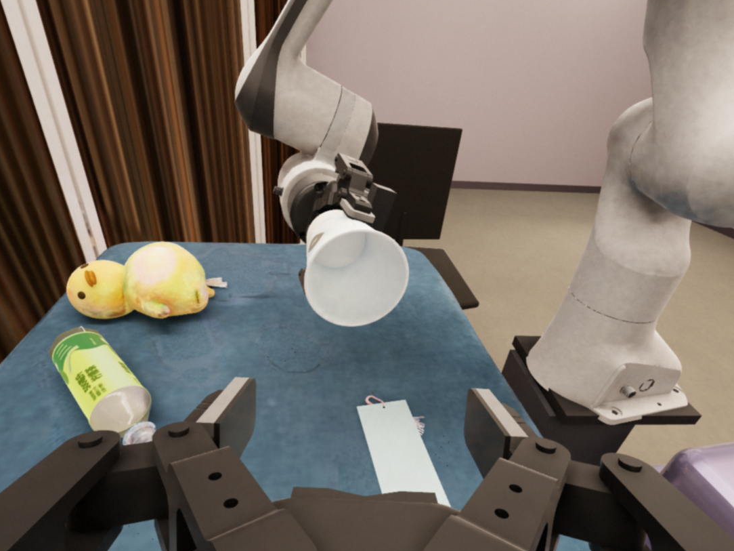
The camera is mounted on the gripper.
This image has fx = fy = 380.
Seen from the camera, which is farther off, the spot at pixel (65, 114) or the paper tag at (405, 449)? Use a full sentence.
Between the spot at pixel (65, 114) and the paper tag at (405, 449), the one lying at greater depth is the spot at pixel (65, 114).
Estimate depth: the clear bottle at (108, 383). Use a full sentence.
The z-distance from the camera to the clear bottle at (108, 383) is 16.8in.
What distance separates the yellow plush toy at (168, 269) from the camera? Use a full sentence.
Relative to the camera, the yellow plush toy at (168, 269) sits at a depth of 23.2in.
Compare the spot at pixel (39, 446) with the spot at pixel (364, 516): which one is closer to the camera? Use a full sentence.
Of the spot at pixel (39, 446) and the spot at pixel (364, 516), the shallower in depth is the spot at pixel (364, 516).
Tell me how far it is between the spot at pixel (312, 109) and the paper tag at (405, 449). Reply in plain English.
Straight-line distance, the spot at pixel (312, 109) to the paper tag at (405, 449): 16.6in.
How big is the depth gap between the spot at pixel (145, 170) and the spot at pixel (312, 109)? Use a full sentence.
The camera's distance to the spot at pixel (145, 170) is greater than its distance to the spot at pixel (312, 109) by 25.6in.
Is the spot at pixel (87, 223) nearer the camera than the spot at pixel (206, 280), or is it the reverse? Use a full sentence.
Between the spot at pixel (87, 223) and the spot at pixel (206, 280), the one that comes first in depth is the spot at pixel (206, 280).
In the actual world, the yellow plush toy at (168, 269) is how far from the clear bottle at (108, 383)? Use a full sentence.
From the yellow plush toy at (168, 269) to the clear bottle at (108, 383) it is 8.2in.
